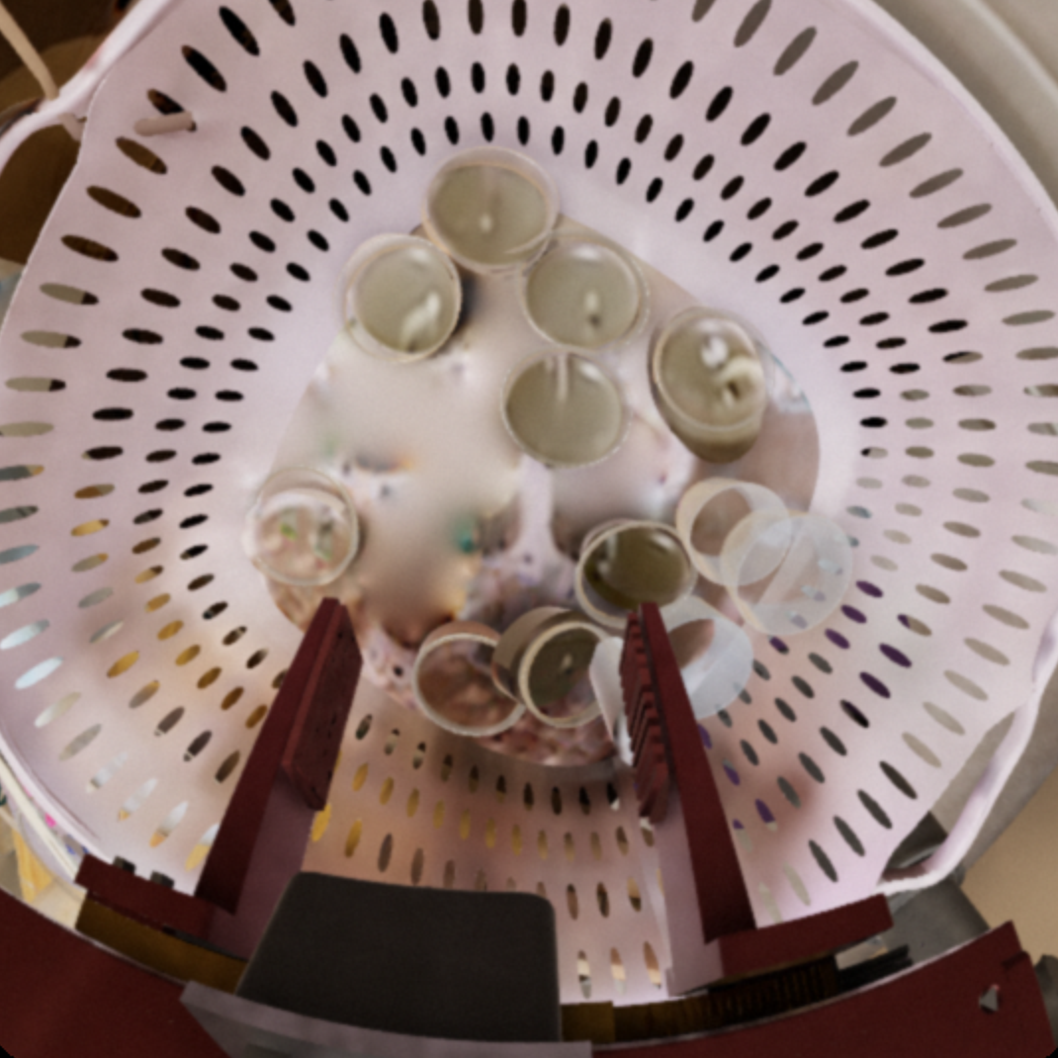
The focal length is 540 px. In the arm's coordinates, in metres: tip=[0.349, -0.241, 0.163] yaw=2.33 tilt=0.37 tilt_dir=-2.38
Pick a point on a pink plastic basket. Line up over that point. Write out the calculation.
Pink plastic basket: at (412, 459)
Going straight down, the gripper lands at: (503, 545)
Error right in the picture ≈ -0.033 m
Error up in the picture ≈ 0.032 m
Picture right, in the arm's axes = (cos(yaw), sin(yaw)) = (cos(2.33), sin(2.33)) = (-0.688, 0.725)
Picture up, in the arm's axes = (-sin(yaw), cos(yaw)) = (-0.725, -0.688)
Move = error right · picture right + error up · picture up = -0.033 · (-0.688, 0.725) + 0.032 · (-0.725, -0.688) = (0.000, -0.046) m
New position = tip + move = (0.349, -0.241) + (0.000, -0.046) = (0.349, -0.287) m
Distance to move = √(0.000² + (-0.046)²) = 0.046 m
Lined up before the move (within 0.02 m)? 0.046 ≥ 0.02, so no
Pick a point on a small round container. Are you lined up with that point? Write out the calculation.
Small round container: at (558, 430)
Going straight down, the gripper lands at: (503, 545)
Error right in the picture ≈ 0.019 m
Error up in the picture ≈ 0.044 m
Picture right, in the arm's axes = (cos(yaw), sin(yaw)) = (cos(2.33), sin(2.33)) = (-0.688, 0.725)
Picture up, in the arm's axes = (-sin(yaw), cos(yaw)) = (-0.725, -0.688)
Move = error right · picture right + error up · picture up = 0.019 · (-0.688, 0.725) + 0.044 · (-0.725, -0.688) = (-0.045, -0.016) m
New position = tip + move = (0.349, -0.241) + (-0.045, -0.016) = (0.304, -0.257) m
Distance to move = √((-0.045)² + (-0.016)²) = 0.048 m
Lined up (within 0.02 m)? 0.048 ≥ 0.02, so no
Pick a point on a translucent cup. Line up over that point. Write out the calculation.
Translucent cup: at (726, 649)
Going straight down, the gripper lands at: (503, 545)
Error right in the picture ≈ 0.088 m
Error up in the picture ≈ -0.042 m
Picture right, in the arm's axes = (cos(yaw), sin(yaw)) = (cos(2.33), sin(2.33)) = (-0.688, 0.725)
Picture up, in the arm's axes = (-sin(yaw), cos(yaw)) = (-0.725, -0.688)
Move = error right · picture right + error up · picture up = 0.088 · (-0.688, 0.725) + (-0.042) · (-0.725, -0.688) = (-0.030, 0.093) m
New position = tip + move = (0.349, -0.241) + (-0.030, 0.093) = (0.319, -0.148) m
Distance to move = √((-0.030)² + 0.093²) = 0.098 m
Lined up before the move (within 0.02 m)? 0.098 ≥ 0.02, so no
